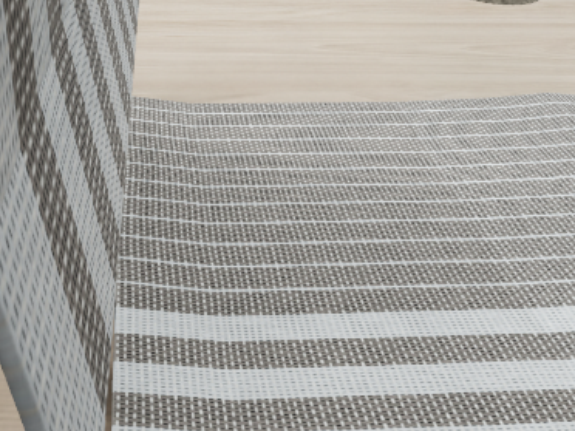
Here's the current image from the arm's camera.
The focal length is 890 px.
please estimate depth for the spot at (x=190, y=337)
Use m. 0.236 m
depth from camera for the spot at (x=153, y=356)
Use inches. 8.9 in
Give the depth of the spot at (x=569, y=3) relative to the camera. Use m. 0.544 m
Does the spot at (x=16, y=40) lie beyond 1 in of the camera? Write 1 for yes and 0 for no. 1
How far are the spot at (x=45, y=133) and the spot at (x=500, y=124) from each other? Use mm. 312 mm
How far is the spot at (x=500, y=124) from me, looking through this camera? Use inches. 14.6 in
